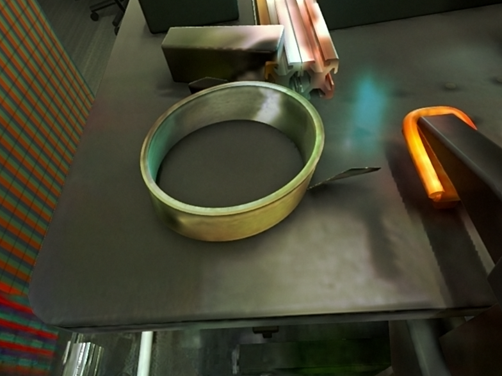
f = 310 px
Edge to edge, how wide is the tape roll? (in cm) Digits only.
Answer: 7.8
